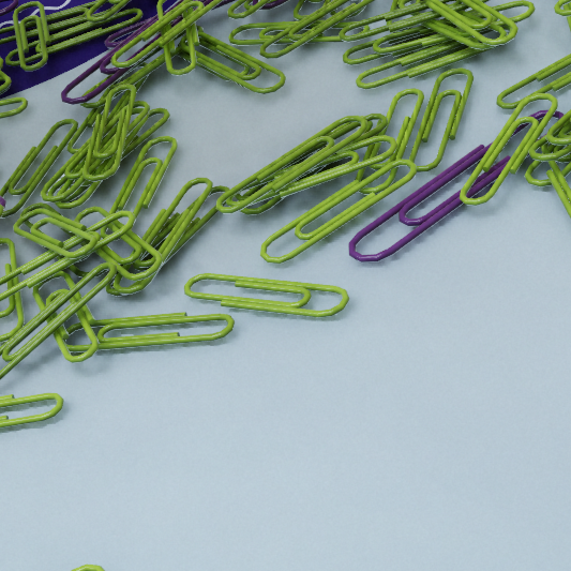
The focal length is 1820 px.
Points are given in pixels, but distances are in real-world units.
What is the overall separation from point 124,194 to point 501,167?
0.244 ft

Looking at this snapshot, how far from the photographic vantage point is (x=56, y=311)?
0.319 metres

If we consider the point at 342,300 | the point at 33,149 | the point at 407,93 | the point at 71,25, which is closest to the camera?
the point at 342,300

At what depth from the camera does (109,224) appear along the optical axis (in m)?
0.335

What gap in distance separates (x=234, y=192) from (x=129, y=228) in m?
0.020

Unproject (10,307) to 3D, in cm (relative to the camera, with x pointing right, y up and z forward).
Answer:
(-5.0, -0.4, 32.8)

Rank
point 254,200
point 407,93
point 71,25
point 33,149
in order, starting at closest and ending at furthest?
point 254,200 → point 407,93 → point 33,149 → point 71,25

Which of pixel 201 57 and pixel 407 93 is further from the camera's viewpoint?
pixel 201 57

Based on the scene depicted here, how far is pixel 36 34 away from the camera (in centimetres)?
41.3

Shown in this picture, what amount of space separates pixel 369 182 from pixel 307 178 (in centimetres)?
1.1

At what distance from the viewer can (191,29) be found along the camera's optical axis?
0.383 metres

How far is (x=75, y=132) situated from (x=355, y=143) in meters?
0.068

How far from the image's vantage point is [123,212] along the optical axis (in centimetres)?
33.2

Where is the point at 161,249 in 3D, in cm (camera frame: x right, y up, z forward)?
(-2.2, 0.7, 32.6)

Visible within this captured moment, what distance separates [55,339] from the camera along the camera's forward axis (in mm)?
314

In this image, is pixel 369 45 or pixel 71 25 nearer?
pixel 369 45

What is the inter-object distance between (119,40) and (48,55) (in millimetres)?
16

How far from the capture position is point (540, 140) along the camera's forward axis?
1.028ft

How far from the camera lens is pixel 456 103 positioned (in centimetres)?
33.9

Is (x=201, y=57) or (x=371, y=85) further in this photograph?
(x=201, y=57)

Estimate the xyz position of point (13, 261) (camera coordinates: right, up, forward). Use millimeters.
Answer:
(-51, 4, 340)

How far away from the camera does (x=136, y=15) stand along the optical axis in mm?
405

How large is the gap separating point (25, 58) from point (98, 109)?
0.134 ft
